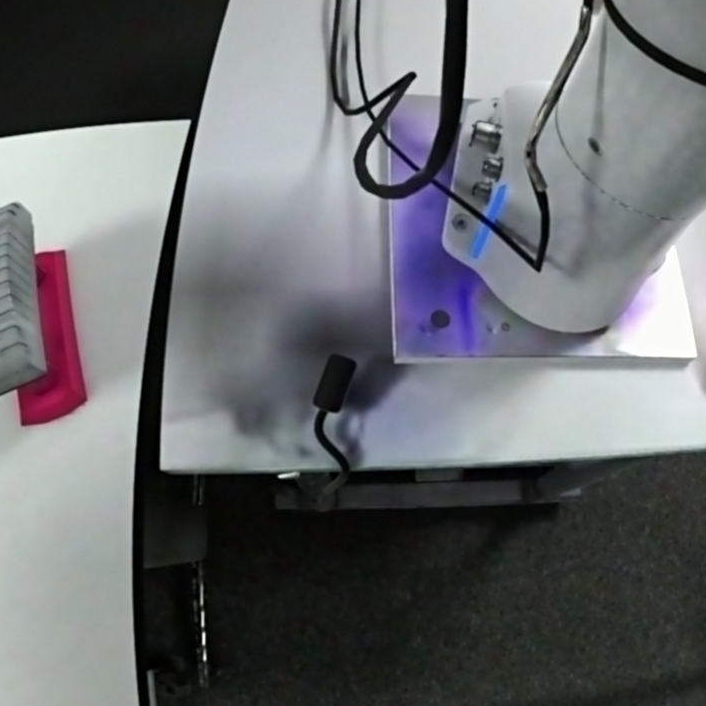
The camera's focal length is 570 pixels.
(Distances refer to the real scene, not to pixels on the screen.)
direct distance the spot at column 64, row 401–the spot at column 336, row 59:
39.5 centimeters
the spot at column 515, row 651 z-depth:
102.0 centimeters
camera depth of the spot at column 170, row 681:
99.4 centimeters
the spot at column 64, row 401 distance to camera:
41.5 centimeters
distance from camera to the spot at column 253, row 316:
43.1 centimeters
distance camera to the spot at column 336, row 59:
51.7 centimeters
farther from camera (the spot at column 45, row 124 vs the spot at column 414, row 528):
the spot at column 45, row 124
